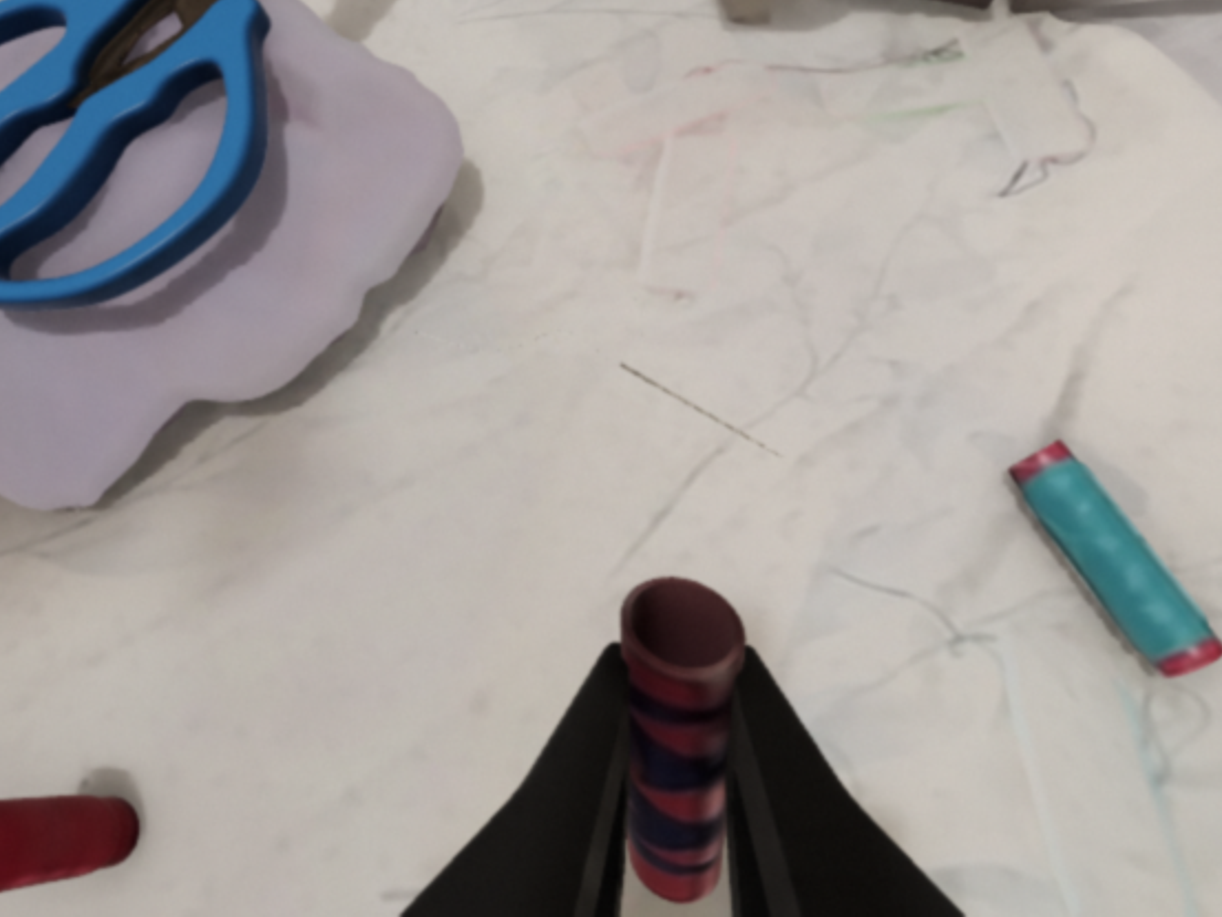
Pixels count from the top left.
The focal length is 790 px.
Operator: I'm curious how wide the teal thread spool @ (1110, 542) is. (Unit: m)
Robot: 0.017
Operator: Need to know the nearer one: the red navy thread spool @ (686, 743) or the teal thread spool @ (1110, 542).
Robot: red navy thread spool
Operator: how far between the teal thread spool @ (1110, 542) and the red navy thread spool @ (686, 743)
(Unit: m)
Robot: 0.133
